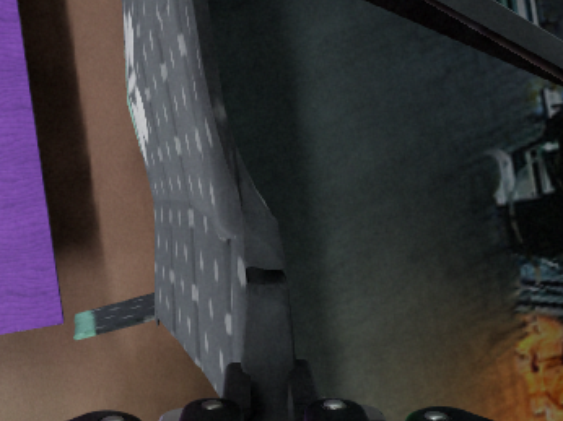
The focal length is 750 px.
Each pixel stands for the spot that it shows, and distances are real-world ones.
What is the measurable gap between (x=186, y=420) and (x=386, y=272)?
5.018 feet

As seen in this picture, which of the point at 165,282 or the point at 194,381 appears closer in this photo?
the point at 165,282

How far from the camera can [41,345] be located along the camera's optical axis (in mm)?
747

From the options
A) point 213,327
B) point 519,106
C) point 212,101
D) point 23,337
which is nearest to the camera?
point 212,101

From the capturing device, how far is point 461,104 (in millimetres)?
1675

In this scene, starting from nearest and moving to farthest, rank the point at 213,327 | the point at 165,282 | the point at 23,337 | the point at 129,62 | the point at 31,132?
the point at 213,327 → the point at 165,282 → the point at 129,62 → the point at 31,132 → the point at 23,337

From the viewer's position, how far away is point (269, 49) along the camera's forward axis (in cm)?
155.8

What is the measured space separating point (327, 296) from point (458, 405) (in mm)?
397

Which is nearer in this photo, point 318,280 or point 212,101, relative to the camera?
point 212,101

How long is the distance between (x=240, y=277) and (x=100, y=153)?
56.4cm

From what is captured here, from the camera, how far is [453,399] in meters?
1.694

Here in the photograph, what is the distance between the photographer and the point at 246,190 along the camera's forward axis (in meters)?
0.196

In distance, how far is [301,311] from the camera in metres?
1.596

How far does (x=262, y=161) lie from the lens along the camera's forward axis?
156.3 cm

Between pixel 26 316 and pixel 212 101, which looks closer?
pixel 212 101

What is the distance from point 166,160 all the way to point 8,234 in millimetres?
294

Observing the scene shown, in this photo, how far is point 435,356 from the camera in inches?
66.11

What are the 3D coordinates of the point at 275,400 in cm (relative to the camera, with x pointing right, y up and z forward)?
(-0.1, -4.4, 17.5)

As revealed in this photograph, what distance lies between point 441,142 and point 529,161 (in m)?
0.222

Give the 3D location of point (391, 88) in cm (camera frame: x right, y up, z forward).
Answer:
(23.9, 26.7, 163.1)

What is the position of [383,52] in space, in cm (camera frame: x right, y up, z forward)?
(22.1, 34.4, 162.3)

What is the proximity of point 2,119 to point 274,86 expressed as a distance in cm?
97.4

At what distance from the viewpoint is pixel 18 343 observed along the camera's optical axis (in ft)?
2.430
